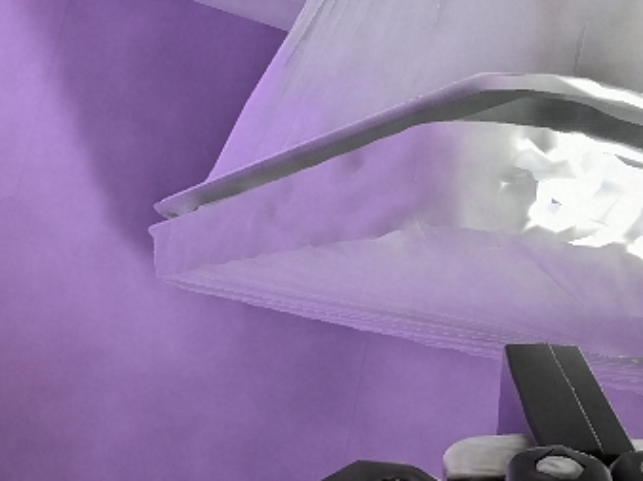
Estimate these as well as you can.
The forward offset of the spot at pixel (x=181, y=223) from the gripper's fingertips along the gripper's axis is 212 millimetres.
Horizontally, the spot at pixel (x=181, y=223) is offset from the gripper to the left.
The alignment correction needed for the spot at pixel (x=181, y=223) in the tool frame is 87 millimetres left and 33 millimetres down.
